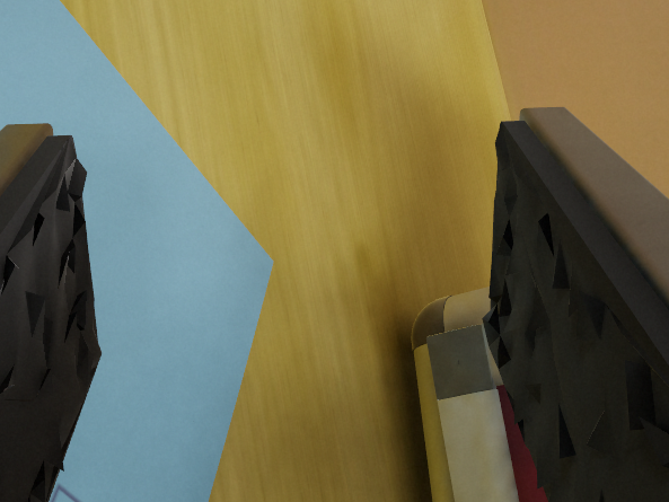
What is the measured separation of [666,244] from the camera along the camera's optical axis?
60mm

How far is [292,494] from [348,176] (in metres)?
0.108

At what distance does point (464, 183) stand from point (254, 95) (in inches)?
5.86

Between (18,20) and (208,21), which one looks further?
(208,21)

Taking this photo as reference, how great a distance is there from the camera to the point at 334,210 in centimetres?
30.1

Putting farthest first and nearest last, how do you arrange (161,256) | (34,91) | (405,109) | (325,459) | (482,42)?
(482,42), (405,109), (325,459), (161,256), (34,91)

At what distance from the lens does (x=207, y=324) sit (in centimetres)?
22.8

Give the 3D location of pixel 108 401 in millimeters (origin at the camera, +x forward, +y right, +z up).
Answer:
(195, -43, -29)

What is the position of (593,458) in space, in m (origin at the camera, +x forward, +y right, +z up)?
(0.061, 0.015, -0.012)

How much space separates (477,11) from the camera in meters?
0.483

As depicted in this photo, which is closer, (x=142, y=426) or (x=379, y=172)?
(x=142, y=426)

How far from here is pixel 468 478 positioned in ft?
0.908

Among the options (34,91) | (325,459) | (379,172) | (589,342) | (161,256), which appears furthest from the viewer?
(379,172)

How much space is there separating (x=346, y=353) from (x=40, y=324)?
0.216 m

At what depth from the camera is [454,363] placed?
0.284 meters

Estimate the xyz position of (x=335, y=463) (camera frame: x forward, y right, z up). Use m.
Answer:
(0.265, 0.000, -0.055)

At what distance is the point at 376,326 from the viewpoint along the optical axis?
30.5cm

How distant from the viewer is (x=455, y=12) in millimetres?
452

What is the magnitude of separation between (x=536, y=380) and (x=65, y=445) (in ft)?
0.122

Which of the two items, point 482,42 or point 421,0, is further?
point 482,42

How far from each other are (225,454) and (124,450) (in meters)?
0.035

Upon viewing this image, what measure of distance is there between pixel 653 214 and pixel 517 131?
0.071ft

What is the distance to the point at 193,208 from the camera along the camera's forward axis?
236mm
